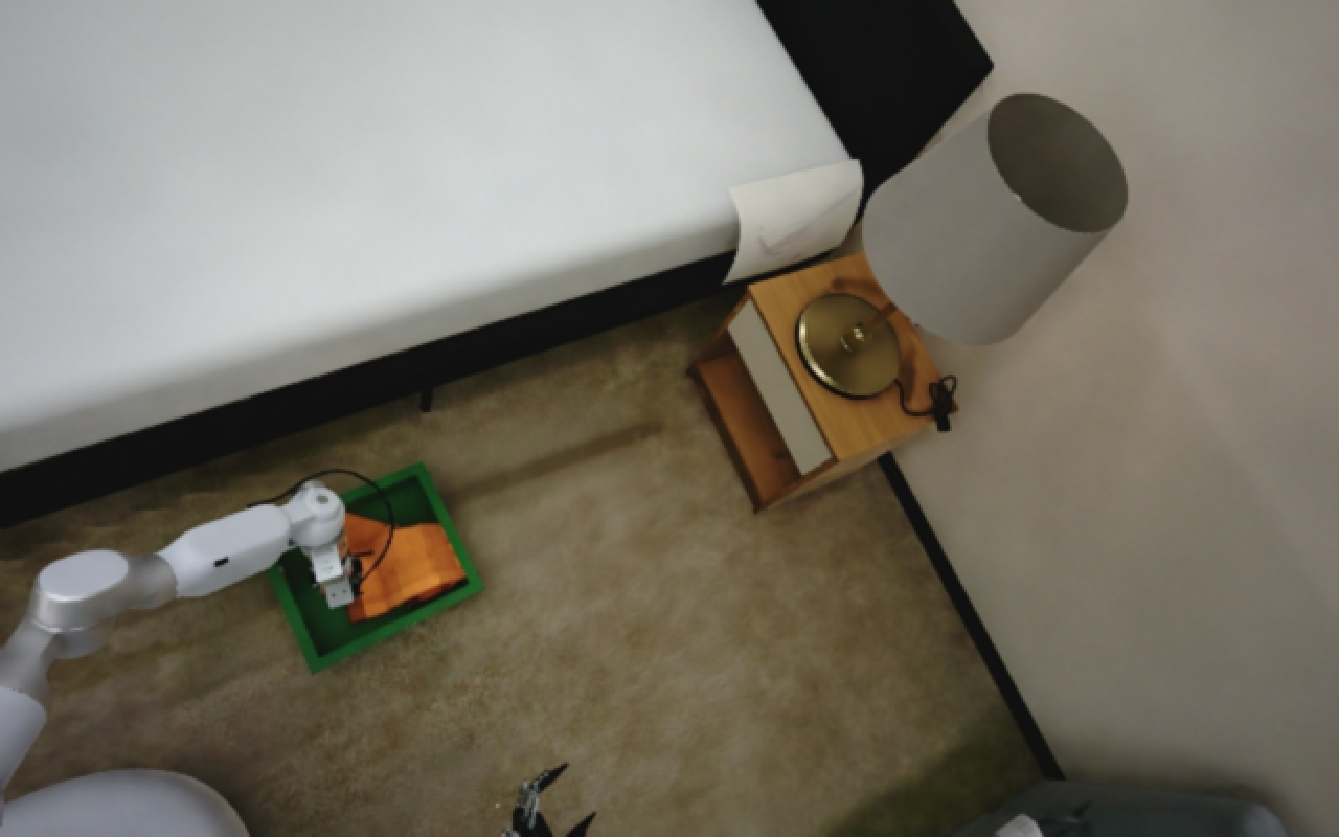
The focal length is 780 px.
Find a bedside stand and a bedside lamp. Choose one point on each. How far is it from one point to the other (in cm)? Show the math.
Bedside stand: pixel (804, 444), depth ≈ 163.4 cm
Bedside lamp: pixel (1024, 183), depth ≈ 131.6 cm
Offset in the image plane ≈ 54.8 cm
Depth offset = 163.4 − 131.6 = 31.8 cm
Straight-line distance = √(offset in the image plane² + depth offset²) = √(54.8² + 31.8²) = 63.4 cm
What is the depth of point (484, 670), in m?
1.620
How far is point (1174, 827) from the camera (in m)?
1.458
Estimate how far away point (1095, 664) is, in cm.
168.9
